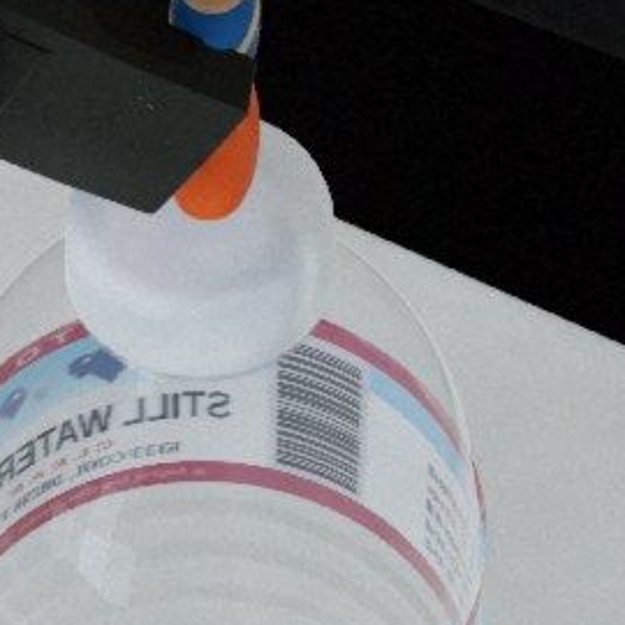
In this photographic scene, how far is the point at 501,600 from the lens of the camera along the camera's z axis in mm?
769

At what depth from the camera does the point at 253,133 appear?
55.5 cm

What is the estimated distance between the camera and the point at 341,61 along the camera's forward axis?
3.414ft

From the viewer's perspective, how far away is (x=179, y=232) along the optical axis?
0.561 metres

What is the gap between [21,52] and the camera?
529 millimetres

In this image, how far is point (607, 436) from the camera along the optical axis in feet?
2.580
